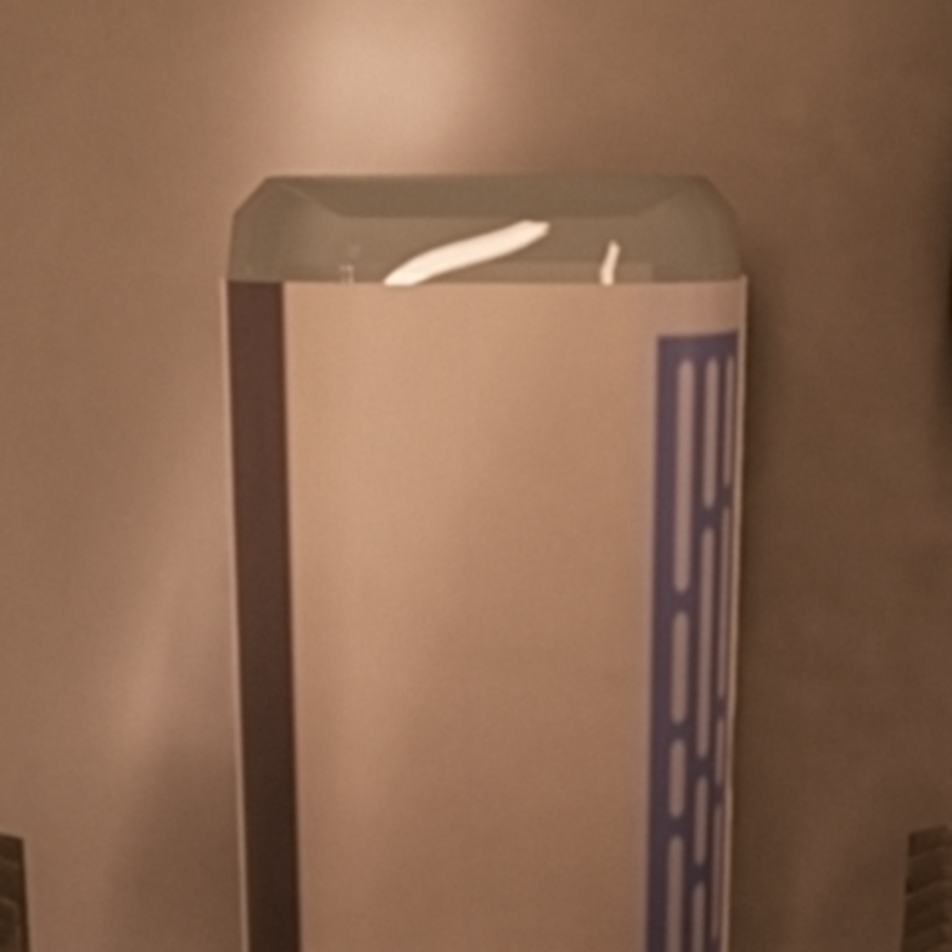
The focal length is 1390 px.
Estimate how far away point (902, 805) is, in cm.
20.9
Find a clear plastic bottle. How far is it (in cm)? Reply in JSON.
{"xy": [518, 352], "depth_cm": 14.2}
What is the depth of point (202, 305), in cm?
20.4
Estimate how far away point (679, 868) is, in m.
0.153
